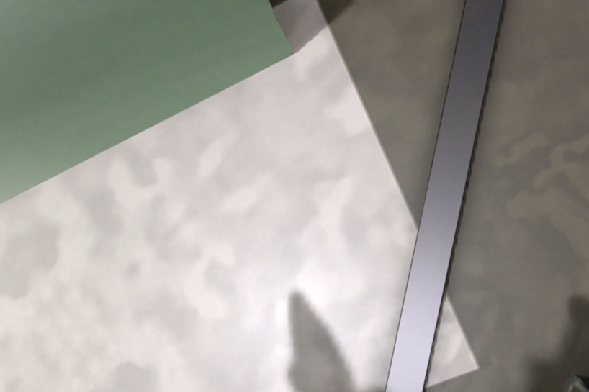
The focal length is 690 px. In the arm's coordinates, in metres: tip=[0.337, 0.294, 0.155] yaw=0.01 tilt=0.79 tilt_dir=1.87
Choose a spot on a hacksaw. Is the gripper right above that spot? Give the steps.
Hacksaw: at (432, 256)
Spot straight below the gripper: (344, 306)
Offset right in the image ≈ 0.032 m
Offset up in the image ≈ 0.019 m
Image right, in the arm's axes = (cos(yaw), sin(yaw)) = (cos(0.01), sin(0.01)) = (1.000, 0.010)
Image up, in the arm's axes = (-sin(yaw), cos(yaw)) = (-0.010, 1.000)
Move = offset right × image right + offset up × image up = 0.032 × (1.000, 0.010) + 0.019 × (-0.010, 1.000) = (0.032, 0.019) m
New position = tip + move = (0.337, 0.294) + (0.032, 0.019) = (0.369, 0.313) m
Length of the move = √(0.032² + 0.019²) = 0.037 m
Lined up (within 0.02 m)? 0.037 ≥ 0.02, so no
